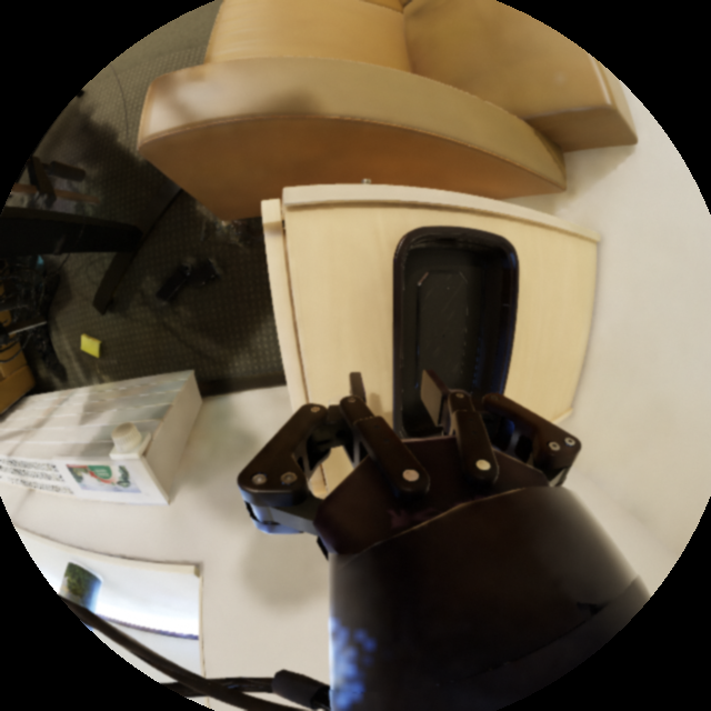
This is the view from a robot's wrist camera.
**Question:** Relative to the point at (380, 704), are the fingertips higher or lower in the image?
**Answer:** Higher

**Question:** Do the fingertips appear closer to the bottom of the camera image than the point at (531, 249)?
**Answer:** Yes

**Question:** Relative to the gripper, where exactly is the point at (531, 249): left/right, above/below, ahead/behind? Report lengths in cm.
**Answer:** Right 21.9 cm, up 11.7 cm, forward 14.1 cm

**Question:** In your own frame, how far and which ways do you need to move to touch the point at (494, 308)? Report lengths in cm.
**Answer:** Right 13.8 cm, up 3.7 cm, forward 10.3 cm

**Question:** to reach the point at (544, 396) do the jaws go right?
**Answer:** Yes

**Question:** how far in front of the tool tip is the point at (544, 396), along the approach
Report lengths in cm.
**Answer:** 17.0 cm

